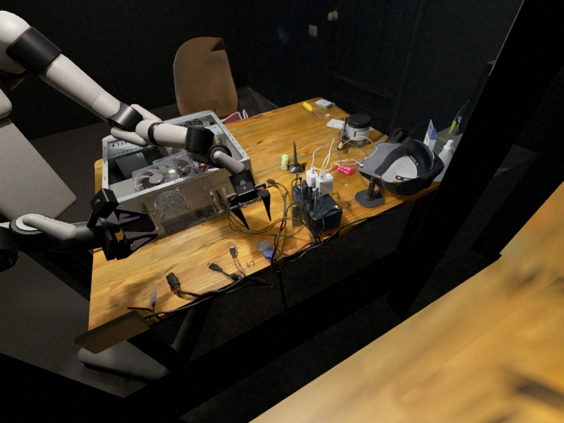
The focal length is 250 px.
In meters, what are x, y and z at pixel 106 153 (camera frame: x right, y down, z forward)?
(-0.589, -0.194, 0.851)

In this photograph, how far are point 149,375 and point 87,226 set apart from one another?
90.3 cm

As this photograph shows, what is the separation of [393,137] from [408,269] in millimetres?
520

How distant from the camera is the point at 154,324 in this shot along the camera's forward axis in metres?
0.679

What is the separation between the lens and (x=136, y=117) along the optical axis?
706 millimetres

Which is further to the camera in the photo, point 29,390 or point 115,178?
point 115,178

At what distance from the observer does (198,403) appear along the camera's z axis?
27.37 inches

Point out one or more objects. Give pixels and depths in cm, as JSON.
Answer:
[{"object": "black stand", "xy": [373, 201], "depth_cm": 82.9}, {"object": "black power cord", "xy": [176, 283], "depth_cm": 64.8}]

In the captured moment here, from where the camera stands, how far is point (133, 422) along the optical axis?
67.7 cm

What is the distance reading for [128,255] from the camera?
54.2 cm

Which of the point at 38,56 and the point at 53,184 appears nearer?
the point at 38,56

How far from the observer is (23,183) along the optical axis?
25.47 inches

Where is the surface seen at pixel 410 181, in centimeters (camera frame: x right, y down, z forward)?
(38.3, -8.8, 75.3)

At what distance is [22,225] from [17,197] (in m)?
0.300

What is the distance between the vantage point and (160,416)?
0.682m

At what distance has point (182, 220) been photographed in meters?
0.801

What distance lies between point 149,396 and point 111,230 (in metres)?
0.527

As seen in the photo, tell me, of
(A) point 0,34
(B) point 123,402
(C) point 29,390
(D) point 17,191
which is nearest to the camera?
(C) point 29,390
